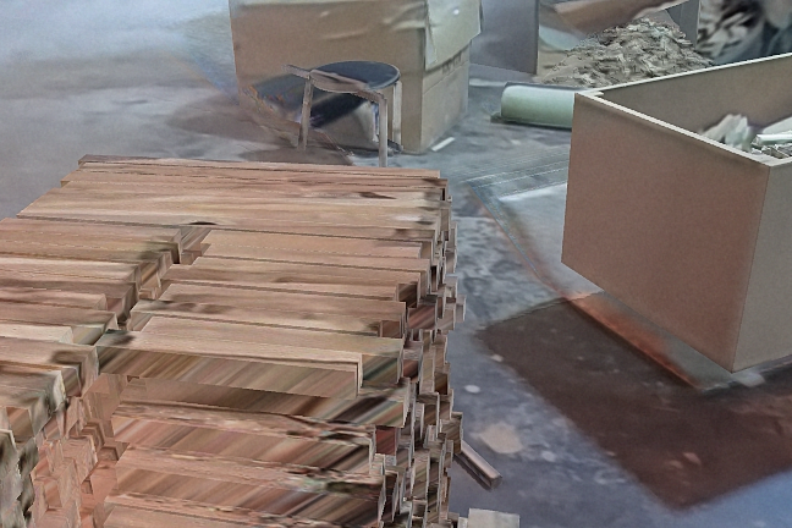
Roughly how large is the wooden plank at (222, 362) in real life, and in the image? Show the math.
Real size ≈ 22.5 cm
Edge pixels: (96, 349), (362, 377)
Size in the image = √((362 − 96)² + (377 − 349)²) = 267 px
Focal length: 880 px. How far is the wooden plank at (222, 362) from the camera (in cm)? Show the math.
Depth = focal length × real size ÷ size in the image = 880 × 22.5 ÷ 267 = 74.2 cm
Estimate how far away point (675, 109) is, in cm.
203.8
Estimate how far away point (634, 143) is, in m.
1.79
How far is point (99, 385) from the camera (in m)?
0.76
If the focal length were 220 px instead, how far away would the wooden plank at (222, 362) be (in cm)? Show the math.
Depth = focal length × real size ÷ size in the image = 220 × 22.5 ÷ 267 = 18.5 cm
